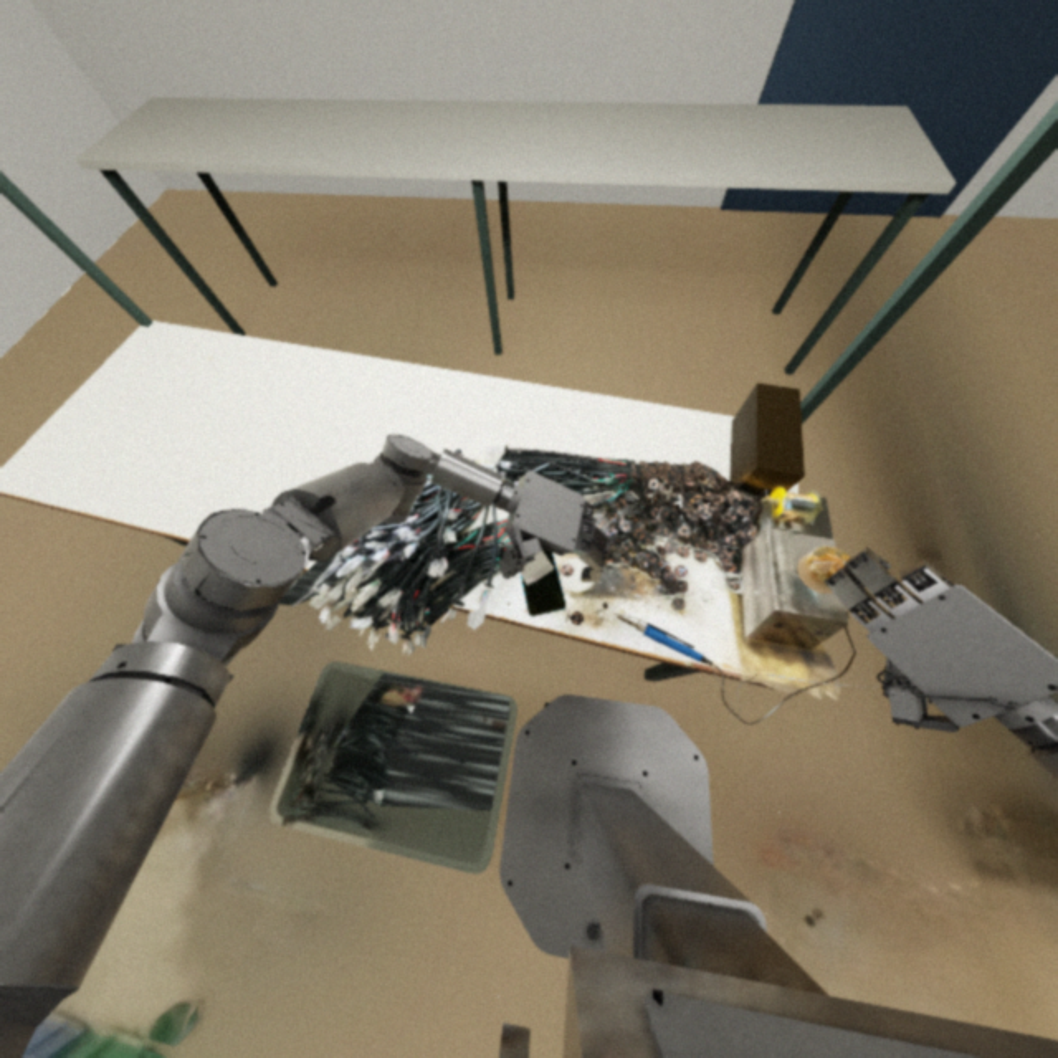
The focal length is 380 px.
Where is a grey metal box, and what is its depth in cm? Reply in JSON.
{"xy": [800, 607], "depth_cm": 61.2}
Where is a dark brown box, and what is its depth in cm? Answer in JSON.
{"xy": [754, 457], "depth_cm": 73.5}
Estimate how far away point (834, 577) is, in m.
0.487
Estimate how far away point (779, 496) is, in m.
0.668
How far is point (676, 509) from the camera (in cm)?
78.1
